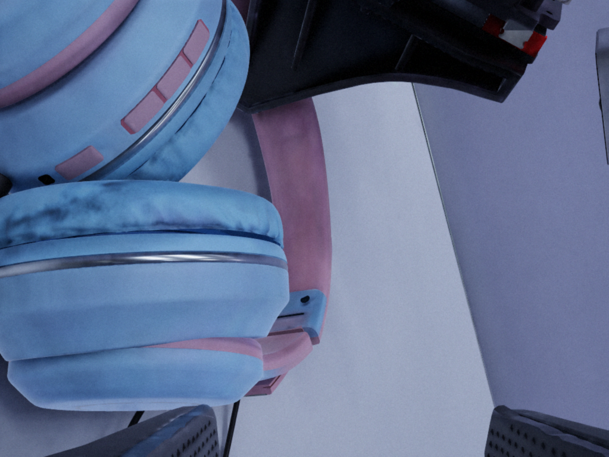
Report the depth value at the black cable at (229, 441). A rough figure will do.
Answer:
Approximately 25 centimeters.
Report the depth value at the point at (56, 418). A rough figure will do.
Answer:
Approximately 19 centimeters.
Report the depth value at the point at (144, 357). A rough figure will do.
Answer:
Approximately 14 centimeters.
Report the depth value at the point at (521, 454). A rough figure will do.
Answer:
Approximately 9 centimeters.
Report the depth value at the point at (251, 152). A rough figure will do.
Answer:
Approximately 31 centimeters.
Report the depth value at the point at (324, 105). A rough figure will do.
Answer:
Approximately 38 centimeters.
